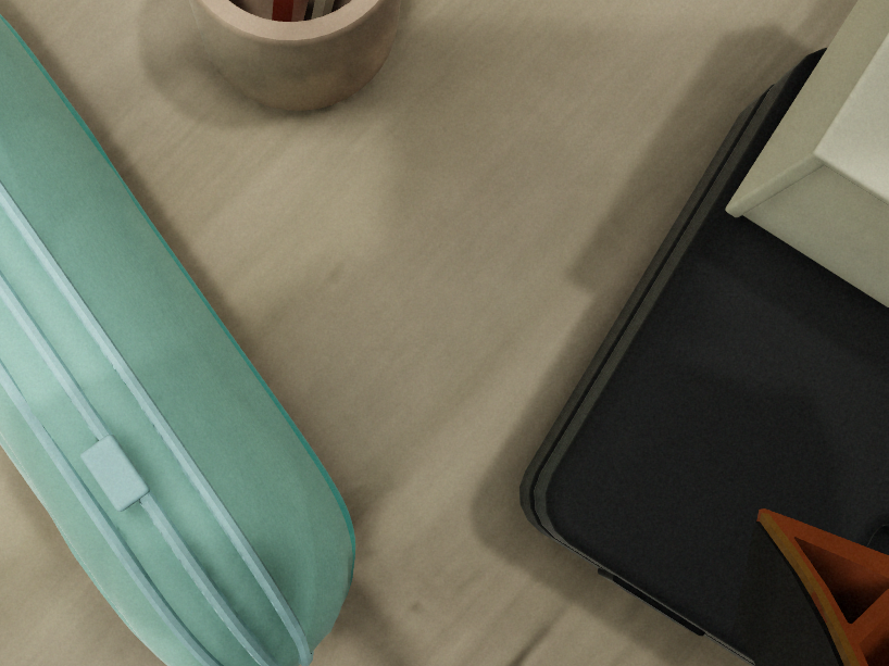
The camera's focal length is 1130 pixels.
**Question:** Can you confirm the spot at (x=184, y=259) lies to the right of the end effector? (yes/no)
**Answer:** No

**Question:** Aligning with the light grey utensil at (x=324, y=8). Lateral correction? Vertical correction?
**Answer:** 0.6 cm left and 3.2 cm up

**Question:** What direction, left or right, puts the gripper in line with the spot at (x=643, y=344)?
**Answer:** Right

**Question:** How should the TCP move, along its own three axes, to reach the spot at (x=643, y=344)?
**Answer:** 7.2 cm right, 3.5 cm down and 13.1 cm forward

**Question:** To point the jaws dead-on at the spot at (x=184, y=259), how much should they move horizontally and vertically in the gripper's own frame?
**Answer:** 4.6 cm left and 3.7 cm down

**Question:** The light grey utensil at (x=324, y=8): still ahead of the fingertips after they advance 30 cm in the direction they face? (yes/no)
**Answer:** No

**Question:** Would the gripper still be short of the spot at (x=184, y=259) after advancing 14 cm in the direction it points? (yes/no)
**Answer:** Yes

